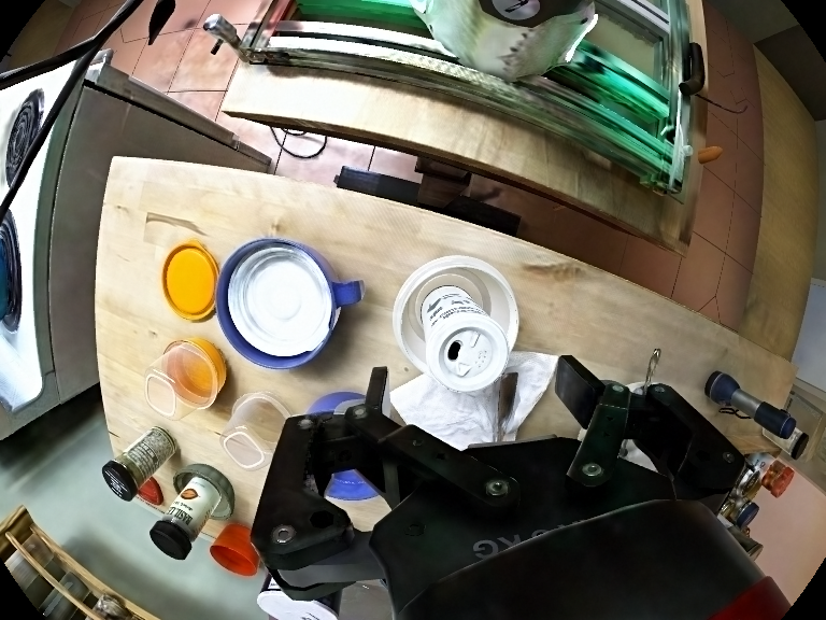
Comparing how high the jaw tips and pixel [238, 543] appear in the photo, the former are higher.
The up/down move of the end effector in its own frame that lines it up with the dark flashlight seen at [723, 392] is 4.0 inches down.
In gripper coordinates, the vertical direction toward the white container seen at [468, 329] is up.
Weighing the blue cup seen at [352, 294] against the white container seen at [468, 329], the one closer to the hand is the white container.
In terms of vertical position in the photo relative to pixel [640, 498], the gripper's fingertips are further up.
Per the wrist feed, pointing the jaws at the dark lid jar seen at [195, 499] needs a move down.
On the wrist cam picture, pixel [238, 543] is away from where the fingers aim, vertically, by 12.1 inches down.
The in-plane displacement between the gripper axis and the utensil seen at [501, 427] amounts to 2.3 inches right and 4.6 inches down.
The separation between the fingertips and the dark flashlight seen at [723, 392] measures 15.6 inches.
